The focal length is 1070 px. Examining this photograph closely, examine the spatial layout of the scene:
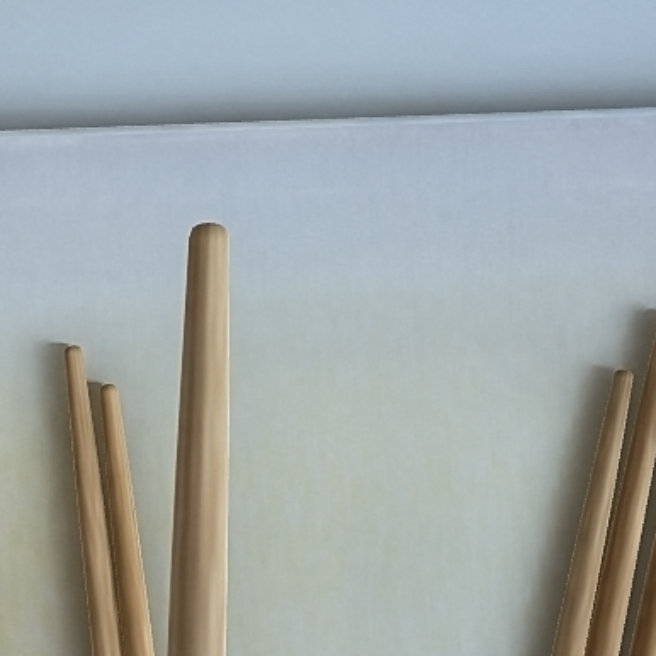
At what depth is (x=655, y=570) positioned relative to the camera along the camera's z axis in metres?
0.220

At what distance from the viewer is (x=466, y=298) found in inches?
8.70

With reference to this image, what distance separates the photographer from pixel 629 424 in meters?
0.224

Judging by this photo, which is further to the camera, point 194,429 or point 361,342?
point 361,342

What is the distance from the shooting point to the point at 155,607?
21.2 cm

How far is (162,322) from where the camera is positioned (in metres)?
0.213

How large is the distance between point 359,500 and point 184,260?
0.197ft

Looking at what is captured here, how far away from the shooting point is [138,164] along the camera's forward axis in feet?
0.701

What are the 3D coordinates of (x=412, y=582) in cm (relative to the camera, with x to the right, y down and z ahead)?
(1.7, 5.2, 21.8)

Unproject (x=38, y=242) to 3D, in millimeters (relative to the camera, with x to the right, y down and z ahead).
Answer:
(-58, -17, 211)

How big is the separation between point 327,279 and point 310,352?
15 millimetres

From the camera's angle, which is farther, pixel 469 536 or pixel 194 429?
pixel 469 536

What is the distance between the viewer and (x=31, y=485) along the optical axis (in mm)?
209

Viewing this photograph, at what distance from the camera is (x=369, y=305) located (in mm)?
218

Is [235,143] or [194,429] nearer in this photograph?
[194,429]

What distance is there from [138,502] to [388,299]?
0.213 ft

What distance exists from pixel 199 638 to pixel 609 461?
14.1 cm

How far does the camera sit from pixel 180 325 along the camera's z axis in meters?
0.214

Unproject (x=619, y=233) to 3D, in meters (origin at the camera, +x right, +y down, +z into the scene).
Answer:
(0.058, -0.019, 0.225)

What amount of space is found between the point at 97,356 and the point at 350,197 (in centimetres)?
6.0

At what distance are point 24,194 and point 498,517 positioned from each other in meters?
0.116
